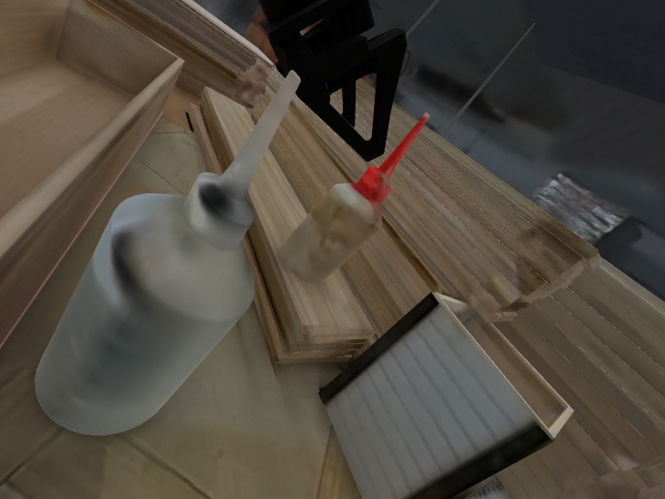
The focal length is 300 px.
**Question:** depth from camera for point (33, 213)
I need it in cm.
**Answer:** 12.6 cm.

**Question:** The white glue bottle at (132, 332) closer than 17 cm to the lens? Reply YES or NO.
**Answer:** YES

**Question:** Please compare the red nozzle glue bottle at (340, 231) and the white slatted box at (439, 416) and say which is nearer to the camera.
**Answer:** The white slatted box is closest.

**Question:** Point (322, 131) vs point (353, 438): is the first one nearer the camera? Reply YES or NO.
**Answer:** NO

**Question:** How far does point (31, 171) lie from the point of view of this shot in cm?
**Answer:** 25.6 cm.

**Question:** Figure out the depth difference between point (59, 209) and the closer point (225, 189)
I need it in cm.
**Answer:** by 2.6 cm

**Question:** At what distance from the camera does point (17, 231) appear in cm?
**Answer:** Roughly 11.7 cm.

